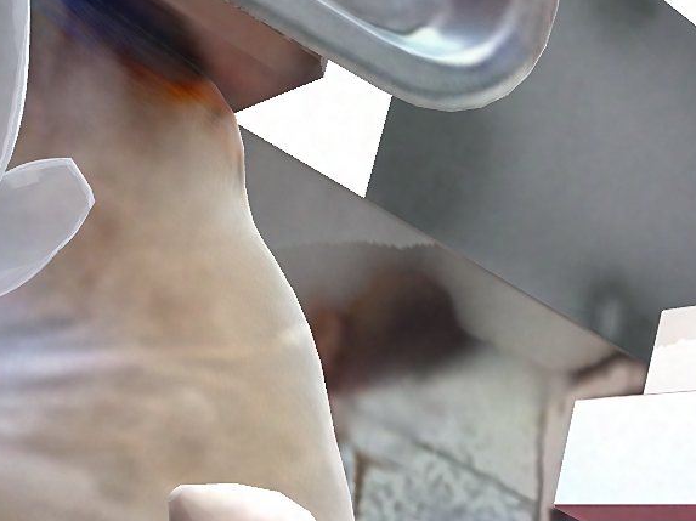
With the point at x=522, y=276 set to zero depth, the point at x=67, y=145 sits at -52 inches.
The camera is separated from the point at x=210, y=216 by 13 inches.
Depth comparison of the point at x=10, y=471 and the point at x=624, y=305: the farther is the point at x=624, y=305.
